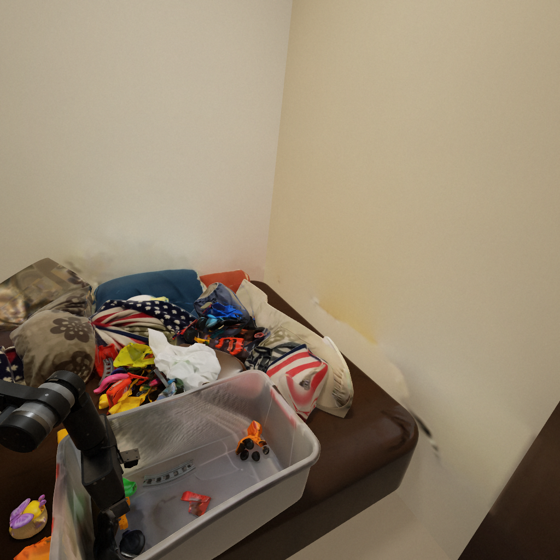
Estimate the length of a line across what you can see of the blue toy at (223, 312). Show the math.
Real size ≈ 15.5 cm
Edge pixels: (201, 307), (241, 316)
Apparent size = √((241 − 201)² + (316 − 307)²) = 41 px
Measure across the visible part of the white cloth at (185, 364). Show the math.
Real size ≈ 20.2 cm
Edge pixels: (154, 356), (218, 374)
Apparent size = √((218 − 154)² + (374 − 356)²) = 66 px
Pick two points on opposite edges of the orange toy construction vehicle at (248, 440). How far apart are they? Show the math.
Real size ≈ 8.5 cm
Edge pixels: (235, 450), (261, 431)
Apparent size = √((261 − 235)² + (450 − 431)²) = 32 px
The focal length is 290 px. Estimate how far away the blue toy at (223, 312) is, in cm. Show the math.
Distance = focal length × real size / apparent size = 290 × 15.5 / 41 = 109.6 cm
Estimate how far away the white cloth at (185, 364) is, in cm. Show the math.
Distance = focal length × real size / apparent size = 290 × 20.2 / 66 = 88.8 cm
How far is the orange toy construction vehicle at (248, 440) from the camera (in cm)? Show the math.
Distance = focal length × real size / apparent size = 290 × 8.5 / 32 = 77.0 cm
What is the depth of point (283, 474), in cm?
53.6
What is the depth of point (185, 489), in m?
0.651
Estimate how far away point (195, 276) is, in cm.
157.0
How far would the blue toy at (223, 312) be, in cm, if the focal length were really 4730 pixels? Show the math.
Distance = focal length × real size / apparent size = 4730 × 15.5 / 41 = 1788.2 cm
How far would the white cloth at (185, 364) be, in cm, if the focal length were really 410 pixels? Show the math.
Distance = focal length × real size / apparent size = 410 × 20.2 / 66 = 125.5 cm
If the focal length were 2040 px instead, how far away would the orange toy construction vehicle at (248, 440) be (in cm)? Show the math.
Distance = focal length × real size / apparent size = 2040 × 8.5 / 32 = 541.9 cm
